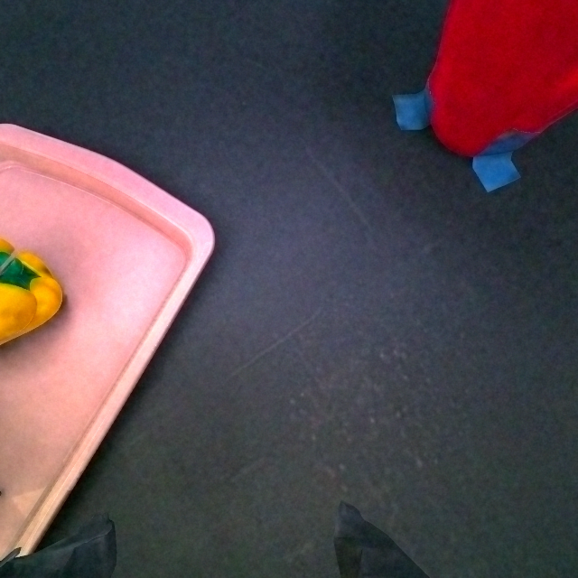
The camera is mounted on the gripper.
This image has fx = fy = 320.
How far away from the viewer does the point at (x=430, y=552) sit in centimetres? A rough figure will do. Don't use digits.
Fourteen centimetres
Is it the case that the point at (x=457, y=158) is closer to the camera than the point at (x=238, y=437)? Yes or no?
No
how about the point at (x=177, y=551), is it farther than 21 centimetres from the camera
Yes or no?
No
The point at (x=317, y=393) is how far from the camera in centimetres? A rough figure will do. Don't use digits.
Fifteen centimetres
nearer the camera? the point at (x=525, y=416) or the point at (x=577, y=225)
The point at (x=525, y=416)
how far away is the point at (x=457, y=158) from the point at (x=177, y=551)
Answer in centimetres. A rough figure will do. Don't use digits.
Twenty-five centimetres
